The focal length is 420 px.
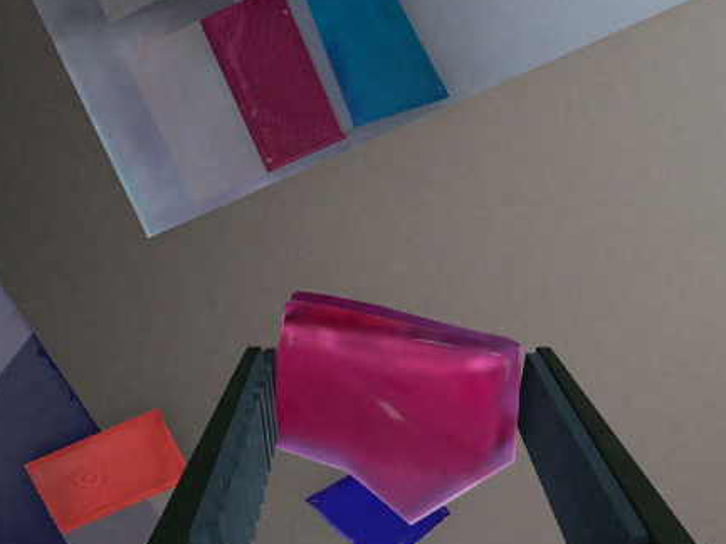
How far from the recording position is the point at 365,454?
0.111 metres

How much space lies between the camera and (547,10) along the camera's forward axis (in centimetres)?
15.3

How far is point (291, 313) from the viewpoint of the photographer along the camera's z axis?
99mm

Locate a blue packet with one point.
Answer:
(355, 9)

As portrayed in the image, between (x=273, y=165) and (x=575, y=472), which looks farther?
(x=273, y=165)

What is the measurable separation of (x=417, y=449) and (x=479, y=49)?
142mm

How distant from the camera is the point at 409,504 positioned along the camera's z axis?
0.117 meters

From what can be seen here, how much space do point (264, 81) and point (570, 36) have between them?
0.118m

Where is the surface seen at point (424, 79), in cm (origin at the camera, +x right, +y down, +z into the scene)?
(2.3, -7.2, 15.2)

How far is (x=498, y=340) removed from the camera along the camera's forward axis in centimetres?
11.3

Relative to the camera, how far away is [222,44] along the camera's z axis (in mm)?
153

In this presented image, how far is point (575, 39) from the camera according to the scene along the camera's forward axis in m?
0.155

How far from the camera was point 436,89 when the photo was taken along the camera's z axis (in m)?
0.153

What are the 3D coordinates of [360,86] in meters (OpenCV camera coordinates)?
(-0.001, -0.069, 0.152)

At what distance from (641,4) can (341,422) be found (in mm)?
184

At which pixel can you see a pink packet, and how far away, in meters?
(385,425), 0.104 meters

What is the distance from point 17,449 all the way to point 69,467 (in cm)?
2.7

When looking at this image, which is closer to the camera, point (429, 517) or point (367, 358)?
point (367, 358)

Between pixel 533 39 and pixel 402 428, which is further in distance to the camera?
pixel 533 39
